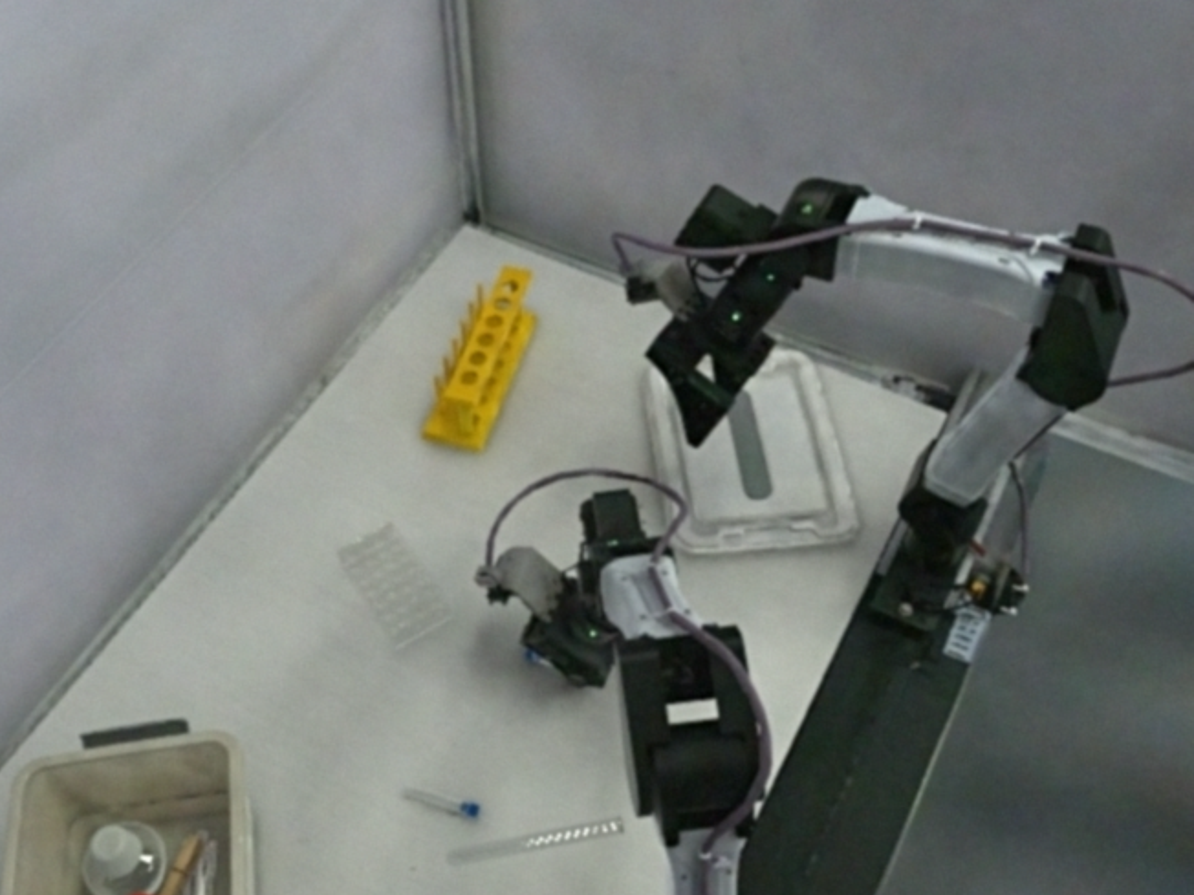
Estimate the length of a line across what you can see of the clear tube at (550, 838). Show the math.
Actual span ≈ 17.8 cm
Opposite edges: (445, 859), (622, 824)
Span in the image = √((622 - 445)² + (859 - 824)²) = 180 px
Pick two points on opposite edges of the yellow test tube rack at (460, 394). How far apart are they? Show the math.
Actual span ≈ 24.8 cm
Opposite edges: (445, 444), (518, 269)
Span in the image = √((518 - 445)² + (444 - 269)²) = 190 px
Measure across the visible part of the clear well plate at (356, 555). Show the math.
Actual span ≈ 13.8 cm
Opposite edges: (362, 535), (426, 631)
Span in the image = √((426 - 362)² + (631 - 535)²) = 115 px
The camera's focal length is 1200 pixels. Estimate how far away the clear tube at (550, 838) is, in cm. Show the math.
Distance from the camera = focal length × actual span / span in the image = 1200 × 17.8 / 180 = 118.7 cm
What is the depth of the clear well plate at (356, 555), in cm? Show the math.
Distance from the camera = focal length × actual span / span in the image = 1200 × 13.8 / 115 = 144.0 cm
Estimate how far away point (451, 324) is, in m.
1.61
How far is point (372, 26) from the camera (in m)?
1.42
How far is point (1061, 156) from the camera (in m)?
1.25
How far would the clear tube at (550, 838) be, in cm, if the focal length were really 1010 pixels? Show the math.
Distance from the camera = focal length × actual span / span in the image = 1010 × 17.8 / 180 = 99.9 cm
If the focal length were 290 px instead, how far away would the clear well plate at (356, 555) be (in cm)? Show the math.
Distance from the camera = focal length × actual span / span in the image = 290 × 13.8 / 115 = 34.8 cm
